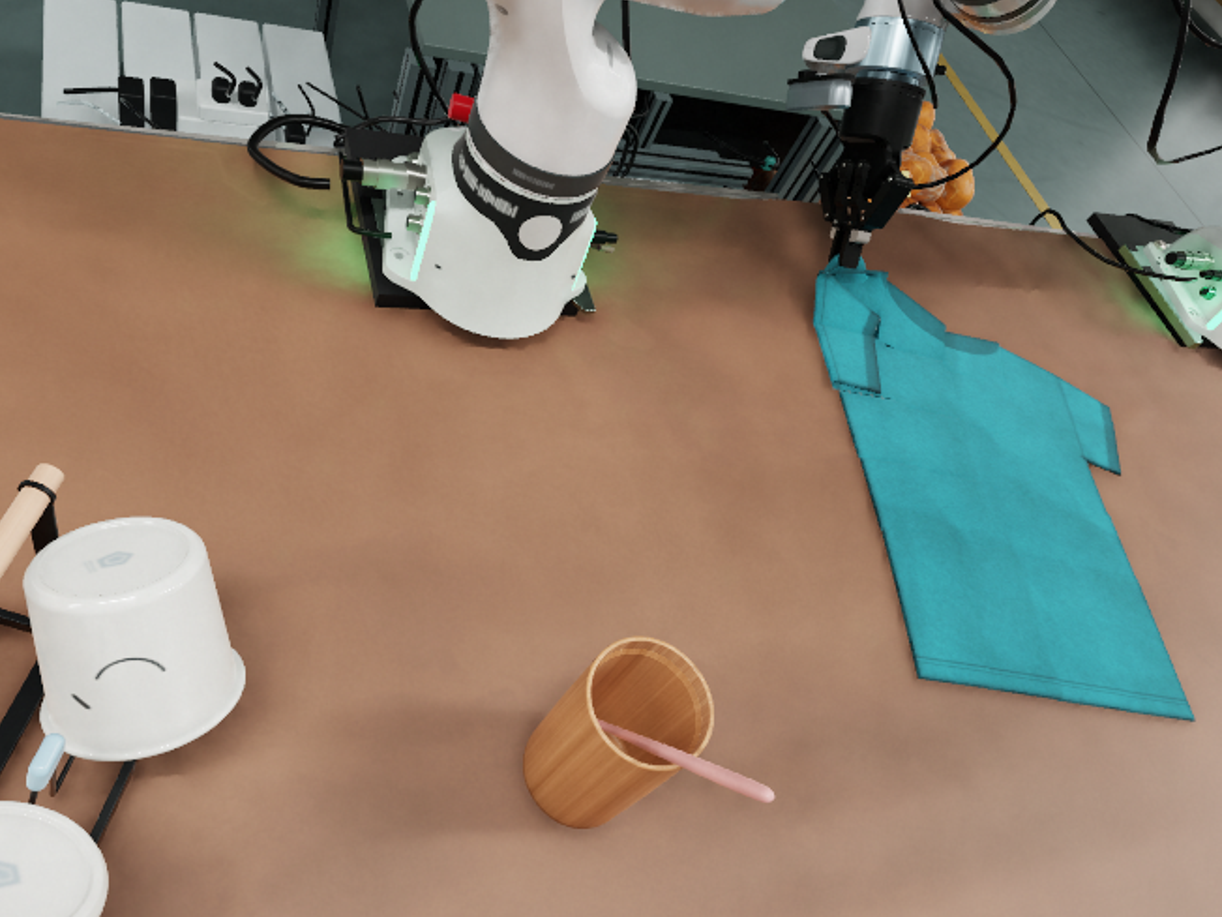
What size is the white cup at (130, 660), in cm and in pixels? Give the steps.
Actual span: about 12.1 cm
Edge pixels: (86, 525), (161, 753)
Span in pixels = sqrt((161 - 86)^2 + (753 - 525)^2) = 240 px
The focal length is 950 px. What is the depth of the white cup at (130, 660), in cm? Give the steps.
Depth = focal length * actual span / span in pixels = 950 * 12.1 / 240 = 47.9 cm
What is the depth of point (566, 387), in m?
0.838
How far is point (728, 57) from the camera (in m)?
1.702
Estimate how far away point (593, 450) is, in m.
0.808
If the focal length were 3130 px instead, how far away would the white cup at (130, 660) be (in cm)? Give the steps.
Depth = focal length * actual span / span in pixels = 3130 * 12.1 / 240 = 157.8 cm
